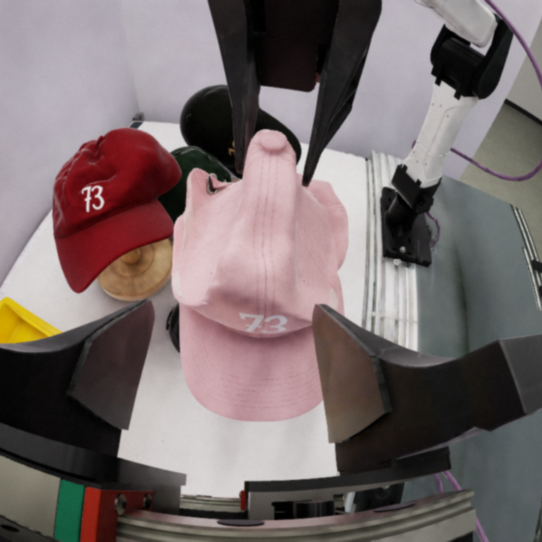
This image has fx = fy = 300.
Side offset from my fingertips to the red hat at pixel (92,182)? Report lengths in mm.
left 188 millimeters
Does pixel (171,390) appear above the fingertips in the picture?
no
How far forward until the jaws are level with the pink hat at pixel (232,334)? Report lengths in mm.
~12 millimeters
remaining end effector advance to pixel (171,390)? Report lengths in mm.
~57 millimeters
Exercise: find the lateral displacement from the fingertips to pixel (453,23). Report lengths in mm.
right 238 millimeters
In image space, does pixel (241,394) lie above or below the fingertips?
below
